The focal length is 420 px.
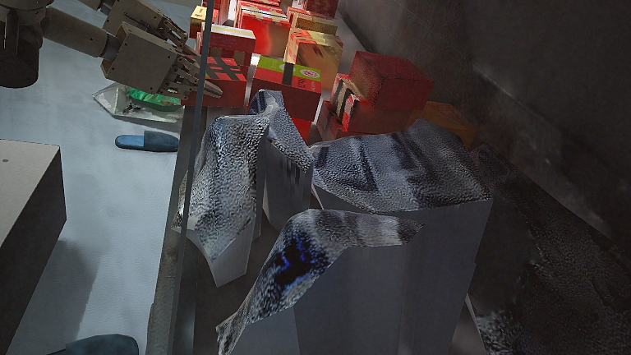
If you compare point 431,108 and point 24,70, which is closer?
point 24,70

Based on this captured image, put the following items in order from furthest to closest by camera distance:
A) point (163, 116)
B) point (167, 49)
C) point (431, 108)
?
point (163, 116), point (431, 108), point (167, 49)

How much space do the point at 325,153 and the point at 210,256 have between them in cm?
24.7

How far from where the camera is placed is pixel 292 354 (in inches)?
12.48

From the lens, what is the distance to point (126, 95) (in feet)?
6.154

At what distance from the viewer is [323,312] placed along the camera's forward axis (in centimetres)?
32.0

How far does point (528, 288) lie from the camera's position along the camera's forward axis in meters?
0.468

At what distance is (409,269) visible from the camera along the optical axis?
350 mm

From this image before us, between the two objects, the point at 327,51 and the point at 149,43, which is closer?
the point at 149,43

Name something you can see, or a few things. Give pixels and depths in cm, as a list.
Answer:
- slipper (161, 140): 167.4 cm
- red box (392, 79): 69.5 cm

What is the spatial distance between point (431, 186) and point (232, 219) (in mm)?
247

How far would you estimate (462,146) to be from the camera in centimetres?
55.5

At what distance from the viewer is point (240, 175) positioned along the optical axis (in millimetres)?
498

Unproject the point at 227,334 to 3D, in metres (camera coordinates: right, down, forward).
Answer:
(-0.079, 0.140, 0.380)

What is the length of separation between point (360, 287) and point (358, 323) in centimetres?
3.2

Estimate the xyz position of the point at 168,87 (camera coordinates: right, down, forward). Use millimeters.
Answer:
(-247, -152, 714)

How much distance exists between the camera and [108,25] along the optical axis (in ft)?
2.601

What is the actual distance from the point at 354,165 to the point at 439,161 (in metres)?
0.113
